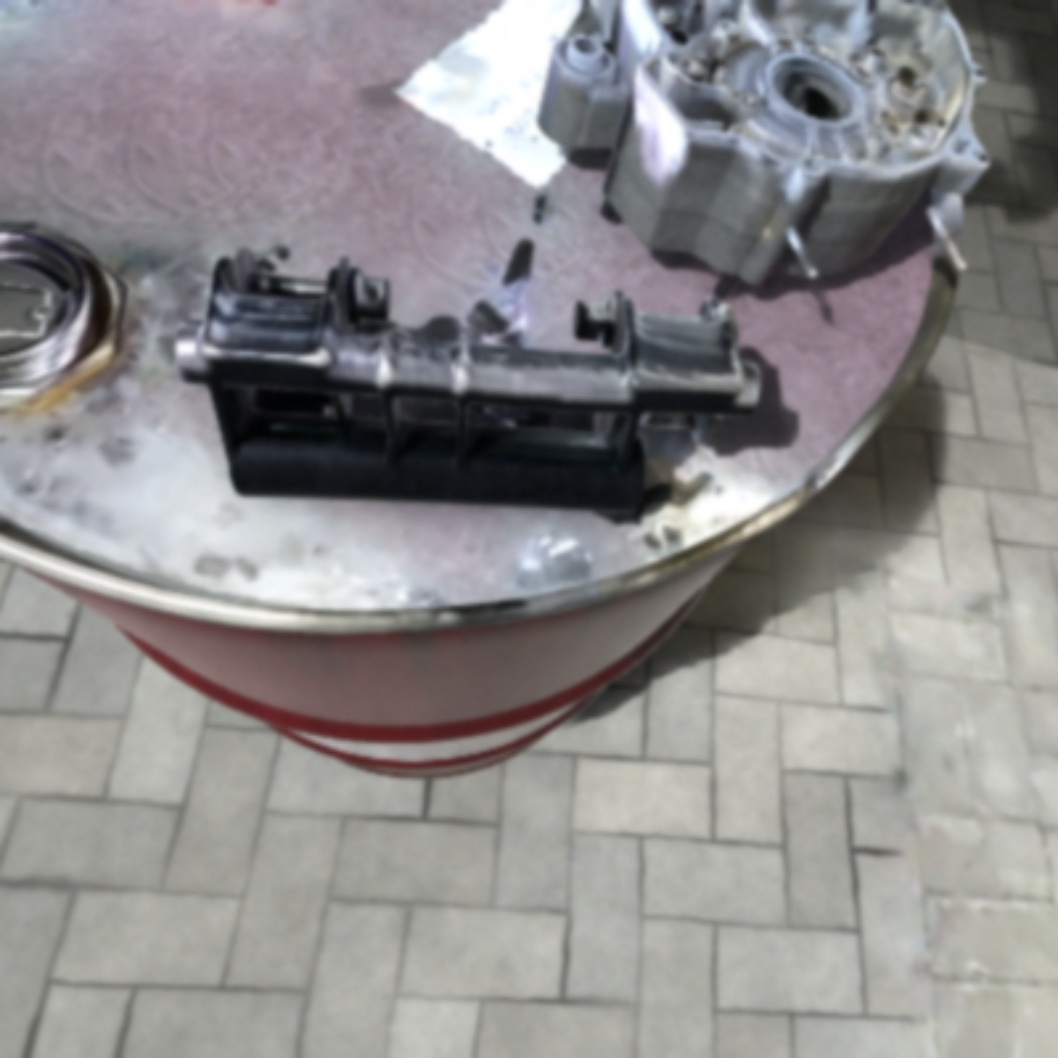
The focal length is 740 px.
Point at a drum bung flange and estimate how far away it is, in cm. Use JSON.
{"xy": [22, 374], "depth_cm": 27.8}
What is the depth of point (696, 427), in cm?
28.9
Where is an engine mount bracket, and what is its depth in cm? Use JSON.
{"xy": [276, 432], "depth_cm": 25.9}
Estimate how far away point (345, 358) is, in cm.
22.9
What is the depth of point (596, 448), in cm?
27.7
